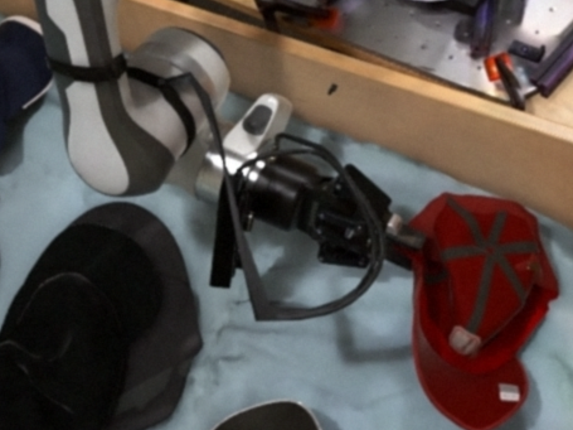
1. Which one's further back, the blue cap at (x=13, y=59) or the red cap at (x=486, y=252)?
The blue cap.
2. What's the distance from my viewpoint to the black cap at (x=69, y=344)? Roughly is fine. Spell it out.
One hundred seven centimetres.
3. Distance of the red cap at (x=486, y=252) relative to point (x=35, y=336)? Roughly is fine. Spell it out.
Fifty-two centimetres.
